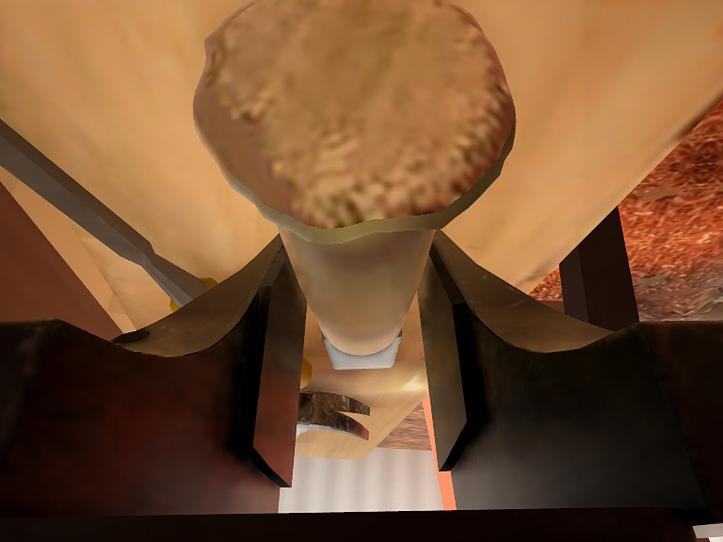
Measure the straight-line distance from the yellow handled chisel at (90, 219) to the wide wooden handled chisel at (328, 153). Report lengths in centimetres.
about 11.2 cm
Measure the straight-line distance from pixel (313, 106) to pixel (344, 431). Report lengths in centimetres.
about 32.9 cm
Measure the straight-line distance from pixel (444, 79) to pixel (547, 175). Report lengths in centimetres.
about 7.9 cm
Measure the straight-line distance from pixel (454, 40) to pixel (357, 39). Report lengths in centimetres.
about 1.3 cm
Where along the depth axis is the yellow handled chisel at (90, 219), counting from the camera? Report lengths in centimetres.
about 14.9 cm
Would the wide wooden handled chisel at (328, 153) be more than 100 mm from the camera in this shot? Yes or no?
no
